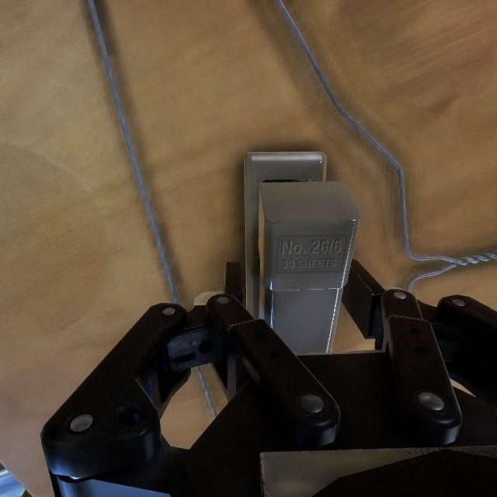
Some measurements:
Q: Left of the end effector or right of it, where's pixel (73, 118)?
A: left
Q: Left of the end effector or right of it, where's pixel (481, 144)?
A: right
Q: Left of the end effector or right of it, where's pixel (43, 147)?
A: left
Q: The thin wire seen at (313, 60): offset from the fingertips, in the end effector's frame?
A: right 8 millimetres, up 97 millimetres and forward 8 millimetres
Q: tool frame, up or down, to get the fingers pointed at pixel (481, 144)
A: up
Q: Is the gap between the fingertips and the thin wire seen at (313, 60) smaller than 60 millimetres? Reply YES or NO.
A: NO
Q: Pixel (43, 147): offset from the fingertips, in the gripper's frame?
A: left 113 millimetres, up 61 millimetres and forward 13 millimetres
